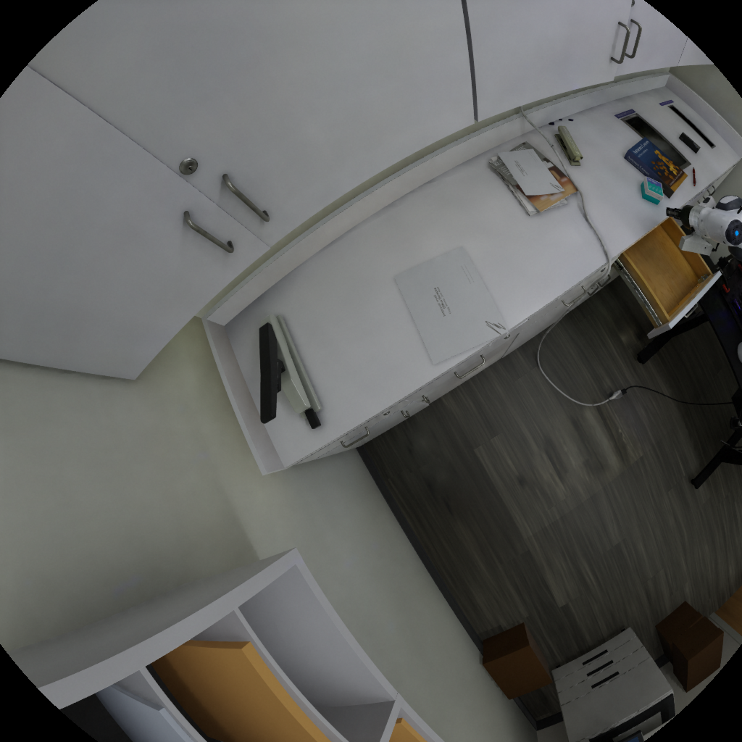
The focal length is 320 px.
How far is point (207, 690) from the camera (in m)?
0.216
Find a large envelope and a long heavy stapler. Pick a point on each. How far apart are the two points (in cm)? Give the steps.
Large envelope: at (459, 296), depth ≈ 88.3 cm
Long heavy stapler: at (274, 373), depth ≈ 82.7 cm
Offset in the image plane ≈ 56.1 cm
Depth offset = 88.3 - 82.7 = 5.6 cm
Straight-line distance = √(offset in the image plane² + depth offset²) = √(56.1² + 5.6²) = 56.4 cm
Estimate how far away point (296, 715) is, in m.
0.188
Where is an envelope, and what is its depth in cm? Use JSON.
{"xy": [532, 172], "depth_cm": 83.2}
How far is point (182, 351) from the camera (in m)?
0.844
